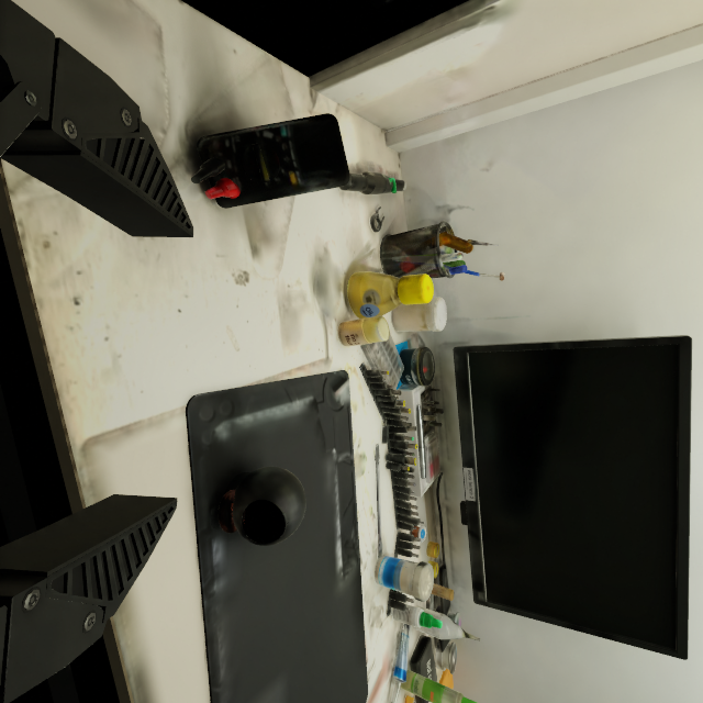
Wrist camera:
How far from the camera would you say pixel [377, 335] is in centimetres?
54.8 centimeters

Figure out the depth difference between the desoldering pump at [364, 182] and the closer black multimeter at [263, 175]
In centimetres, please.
20.9 centimeters

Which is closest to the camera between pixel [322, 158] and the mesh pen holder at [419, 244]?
pixel [322, 158]

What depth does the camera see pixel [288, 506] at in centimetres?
37.3 centimeters

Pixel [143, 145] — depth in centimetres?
13.8 centimeters

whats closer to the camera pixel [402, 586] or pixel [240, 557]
pixel [240, 557]

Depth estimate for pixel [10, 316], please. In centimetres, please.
63.4 centimeters

